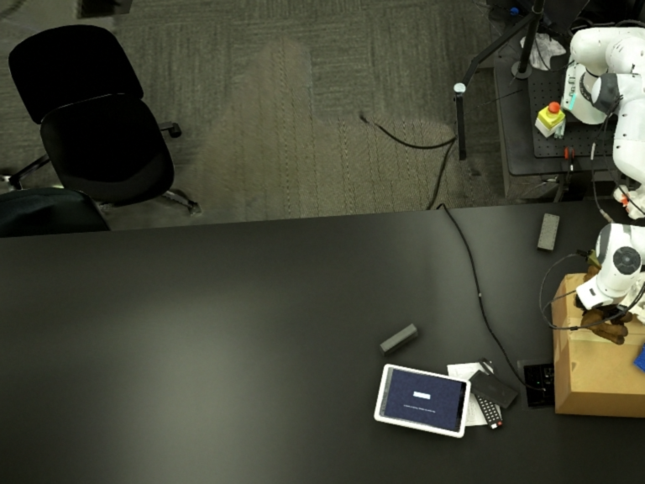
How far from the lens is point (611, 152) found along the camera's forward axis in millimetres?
3074

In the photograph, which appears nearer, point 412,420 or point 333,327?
point 412,420

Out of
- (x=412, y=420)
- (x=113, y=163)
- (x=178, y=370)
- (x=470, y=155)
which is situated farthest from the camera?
(x=470, y=155)

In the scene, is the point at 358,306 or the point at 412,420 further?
the point at 358,306

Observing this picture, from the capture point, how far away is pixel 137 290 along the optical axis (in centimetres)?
316.1

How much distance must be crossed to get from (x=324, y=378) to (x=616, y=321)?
0.91 m

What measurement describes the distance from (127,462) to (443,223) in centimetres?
127.3

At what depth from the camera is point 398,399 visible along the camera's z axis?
2899mm

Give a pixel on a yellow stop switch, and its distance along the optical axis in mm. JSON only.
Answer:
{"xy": [553, 111], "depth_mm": 3013}

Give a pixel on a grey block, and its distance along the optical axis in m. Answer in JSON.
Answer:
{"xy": [548, 233], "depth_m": 3.119}

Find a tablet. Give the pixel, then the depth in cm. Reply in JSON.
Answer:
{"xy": [400, 393], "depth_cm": 291.1}

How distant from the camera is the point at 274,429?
295.3cm

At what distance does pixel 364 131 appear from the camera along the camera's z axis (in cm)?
416.2

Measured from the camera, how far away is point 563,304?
2.81 m

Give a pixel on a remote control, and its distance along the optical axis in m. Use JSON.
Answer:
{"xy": [493, 413], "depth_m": 2.914}

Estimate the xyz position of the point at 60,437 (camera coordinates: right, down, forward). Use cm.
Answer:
(-81.9, 60.9, 298.4)

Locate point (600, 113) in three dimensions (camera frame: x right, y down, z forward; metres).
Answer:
(0.881, -0.405, 3.027)

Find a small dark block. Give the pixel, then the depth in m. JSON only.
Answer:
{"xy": [393, 344], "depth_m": 2.974}

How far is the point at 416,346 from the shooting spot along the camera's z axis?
3029mm

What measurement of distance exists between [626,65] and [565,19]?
688 mm

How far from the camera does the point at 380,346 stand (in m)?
2.98

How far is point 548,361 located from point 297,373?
2.578ft
